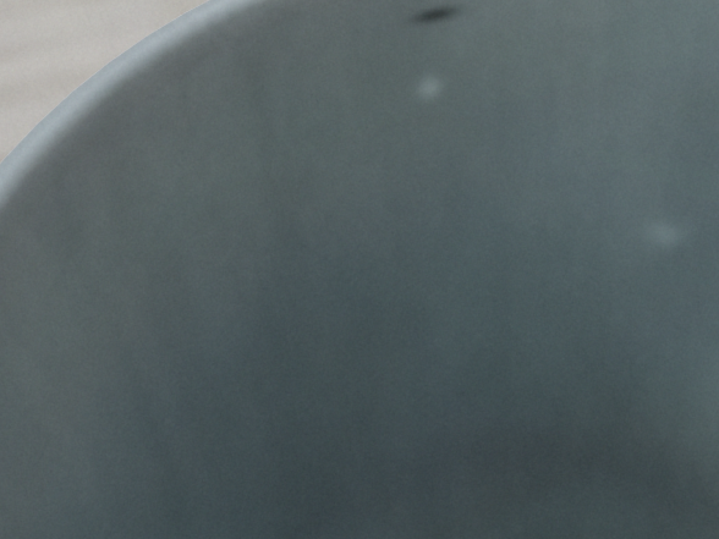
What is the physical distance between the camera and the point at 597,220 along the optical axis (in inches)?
4.76

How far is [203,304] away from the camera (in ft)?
0.37

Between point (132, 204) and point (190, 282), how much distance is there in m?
0.01

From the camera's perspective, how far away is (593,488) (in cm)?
15.5

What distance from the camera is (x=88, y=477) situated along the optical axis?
0.11m

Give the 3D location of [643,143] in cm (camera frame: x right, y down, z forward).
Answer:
(2.1, -0.9, 11.3)

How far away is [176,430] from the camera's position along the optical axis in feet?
0.39

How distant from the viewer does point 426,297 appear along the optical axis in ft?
0.42

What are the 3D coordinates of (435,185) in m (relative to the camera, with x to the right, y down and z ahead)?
(0.006, -0.006, 0.117)

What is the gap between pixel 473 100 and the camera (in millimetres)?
110

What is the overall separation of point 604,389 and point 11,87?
8.91 inches

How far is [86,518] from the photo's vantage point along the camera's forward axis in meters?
0.11

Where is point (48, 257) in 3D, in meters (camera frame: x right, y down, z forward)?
(-0.019, -0.001, 0.095)

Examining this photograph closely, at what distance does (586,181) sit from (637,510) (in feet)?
0.16

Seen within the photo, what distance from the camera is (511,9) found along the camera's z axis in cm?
10.3
